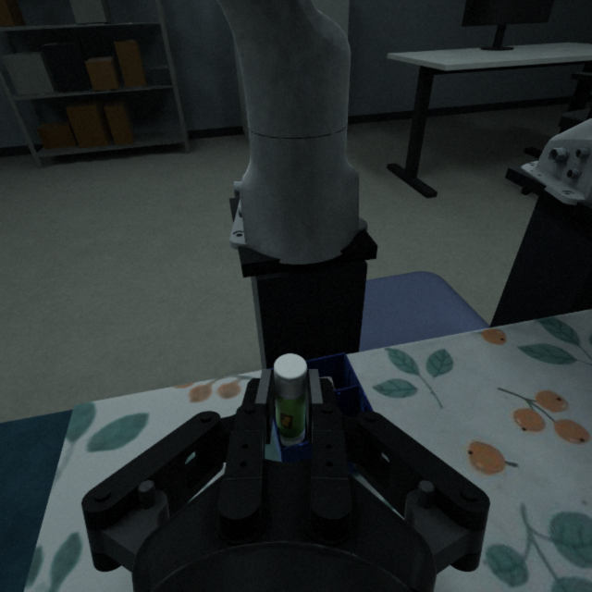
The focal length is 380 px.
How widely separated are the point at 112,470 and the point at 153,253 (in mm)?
1824

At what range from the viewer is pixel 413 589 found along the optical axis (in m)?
0.094

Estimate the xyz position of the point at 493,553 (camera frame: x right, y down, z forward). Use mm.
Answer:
(114, 149, 218)

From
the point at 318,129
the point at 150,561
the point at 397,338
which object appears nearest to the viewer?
the point at 150,561

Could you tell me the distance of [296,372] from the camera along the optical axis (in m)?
0.197

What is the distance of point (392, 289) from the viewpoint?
42.24 inches

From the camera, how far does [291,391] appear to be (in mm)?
200

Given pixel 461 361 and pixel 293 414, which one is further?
pixel 461 361

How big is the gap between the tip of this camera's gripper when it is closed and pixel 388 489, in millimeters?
74

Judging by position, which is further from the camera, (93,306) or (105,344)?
(93,306)

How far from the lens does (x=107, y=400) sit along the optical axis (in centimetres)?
31.4

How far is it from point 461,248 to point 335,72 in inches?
68.51

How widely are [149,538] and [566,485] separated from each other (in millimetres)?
267

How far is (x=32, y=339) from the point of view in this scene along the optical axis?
1.458 meters

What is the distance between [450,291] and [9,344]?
5.193 feet

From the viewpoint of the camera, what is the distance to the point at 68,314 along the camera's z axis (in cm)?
157.5

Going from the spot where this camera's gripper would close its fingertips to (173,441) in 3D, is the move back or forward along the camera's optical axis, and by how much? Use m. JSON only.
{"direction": "back", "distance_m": 0.059}

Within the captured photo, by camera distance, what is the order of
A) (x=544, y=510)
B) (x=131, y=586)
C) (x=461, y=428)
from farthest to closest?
(x=461, y=428) > (x=544, y=510) > (x=131, y=586)

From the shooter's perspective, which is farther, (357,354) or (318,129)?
(318,129)

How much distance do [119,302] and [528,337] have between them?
160.8 cm

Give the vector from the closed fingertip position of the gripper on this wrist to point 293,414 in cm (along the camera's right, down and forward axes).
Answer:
(0.2, 1.6, 0.9)

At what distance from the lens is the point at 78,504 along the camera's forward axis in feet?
0.812

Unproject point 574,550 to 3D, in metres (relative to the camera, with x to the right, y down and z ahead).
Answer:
(0.162, 0.148, 0.218)

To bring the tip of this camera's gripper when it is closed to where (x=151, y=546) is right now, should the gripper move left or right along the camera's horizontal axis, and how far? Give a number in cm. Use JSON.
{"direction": "left", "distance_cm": 3.7}

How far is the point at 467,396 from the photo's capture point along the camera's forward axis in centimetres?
30.6

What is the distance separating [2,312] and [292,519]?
1938mm

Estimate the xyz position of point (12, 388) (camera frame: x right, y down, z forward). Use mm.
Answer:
(-951, 312, 1264)
